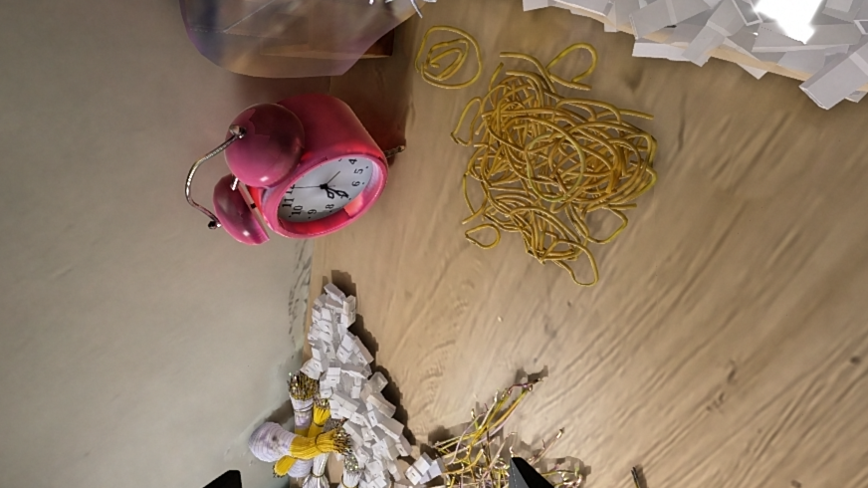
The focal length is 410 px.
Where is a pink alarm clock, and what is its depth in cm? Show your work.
Location: (329, 184)
Opposite edges: (241, 241), (344, 101)
Size in pixels = sqrt((344 - 241)**2 + (241 - 101)**2) = 174 px
Real size ~ 11.1 cm
Depth = focal length * real size / size in pixels = 410 * 11.1 / 174 = 26.2 cm
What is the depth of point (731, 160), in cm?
18.0
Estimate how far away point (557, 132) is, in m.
0.21
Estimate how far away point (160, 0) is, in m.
0.22
